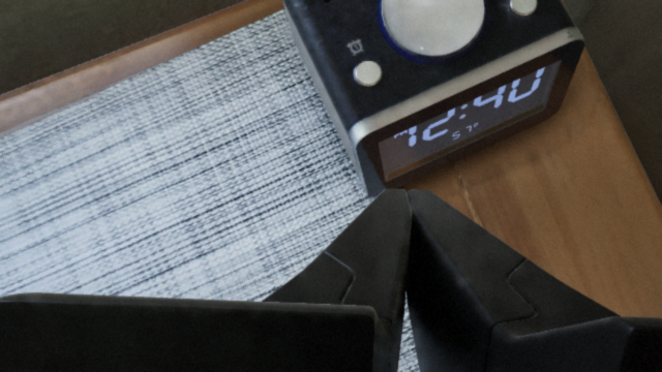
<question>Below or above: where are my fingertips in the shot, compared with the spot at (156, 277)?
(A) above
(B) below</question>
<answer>(A) above</answer>
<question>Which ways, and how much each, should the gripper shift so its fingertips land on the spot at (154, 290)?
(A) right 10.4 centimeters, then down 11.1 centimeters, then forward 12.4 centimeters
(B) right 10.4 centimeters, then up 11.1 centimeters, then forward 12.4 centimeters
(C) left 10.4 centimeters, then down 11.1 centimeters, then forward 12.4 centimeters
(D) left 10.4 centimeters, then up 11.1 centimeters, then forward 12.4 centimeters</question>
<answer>(C) left 10.4 centimeters, then down 11.1 centimeters, then forward 12.4 centimeters</answer>
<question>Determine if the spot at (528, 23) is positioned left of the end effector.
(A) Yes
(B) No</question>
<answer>(B) No</answer>
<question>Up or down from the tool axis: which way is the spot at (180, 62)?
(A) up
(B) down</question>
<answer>(B) down</answer>
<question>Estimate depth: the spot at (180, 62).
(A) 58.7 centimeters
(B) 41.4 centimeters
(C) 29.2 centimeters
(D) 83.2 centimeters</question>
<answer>(C) 29.2 centimeters</answer>
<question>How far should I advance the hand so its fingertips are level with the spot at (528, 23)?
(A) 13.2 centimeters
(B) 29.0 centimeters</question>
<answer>(A) 13.2 centimeters</answer>
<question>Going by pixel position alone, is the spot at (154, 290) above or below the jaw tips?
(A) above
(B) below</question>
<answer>(B) below</answer>
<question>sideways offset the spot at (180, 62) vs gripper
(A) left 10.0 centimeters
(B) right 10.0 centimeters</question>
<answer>(A) left 10.0 centimeters</answer>
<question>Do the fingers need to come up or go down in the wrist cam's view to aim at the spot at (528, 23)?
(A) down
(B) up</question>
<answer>(B) up</answer>
